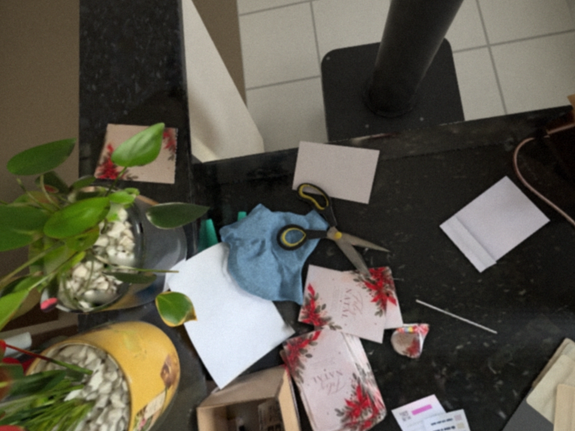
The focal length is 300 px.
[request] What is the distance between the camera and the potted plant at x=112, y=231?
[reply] 39 cm from the camera.
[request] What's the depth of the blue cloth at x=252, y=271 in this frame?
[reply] It's about 51 cm away.
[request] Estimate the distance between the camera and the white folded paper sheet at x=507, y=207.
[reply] It's roughly 52 cm from the lens.
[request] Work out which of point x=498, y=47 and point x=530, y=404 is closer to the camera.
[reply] Point x=530, y=404 is nearer the lens.
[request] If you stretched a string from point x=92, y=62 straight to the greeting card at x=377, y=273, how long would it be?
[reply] ~69 cm
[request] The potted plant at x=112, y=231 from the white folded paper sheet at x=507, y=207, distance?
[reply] The distance is about 63 cm.
